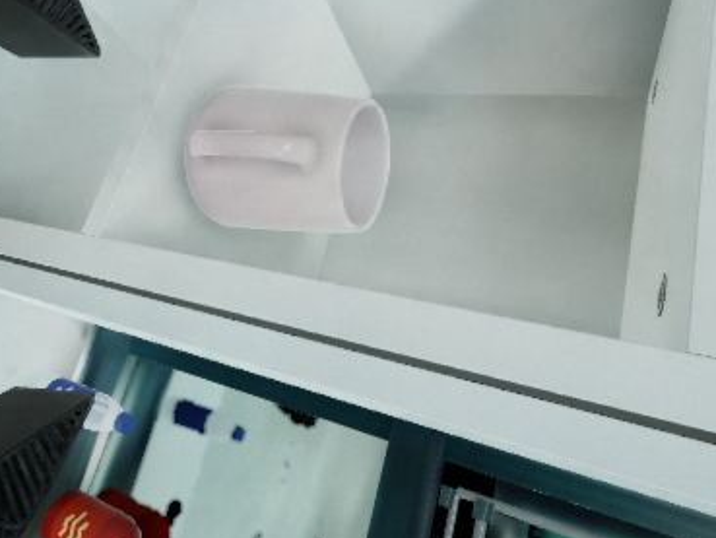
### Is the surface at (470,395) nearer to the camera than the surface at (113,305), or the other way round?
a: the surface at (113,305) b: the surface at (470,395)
b

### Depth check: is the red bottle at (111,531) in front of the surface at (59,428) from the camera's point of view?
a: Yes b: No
b

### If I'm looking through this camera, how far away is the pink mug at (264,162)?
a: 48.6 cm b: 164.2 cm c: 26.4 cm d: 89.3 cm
c

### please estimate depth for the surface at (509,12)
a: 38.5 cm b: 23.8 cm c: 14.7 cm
a

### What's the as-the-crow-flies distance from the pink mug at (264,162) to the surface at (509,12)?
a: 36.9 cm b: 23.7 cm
b

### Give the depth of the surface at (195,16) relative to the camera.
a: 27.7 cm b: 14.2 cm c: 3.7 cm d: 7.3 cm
a

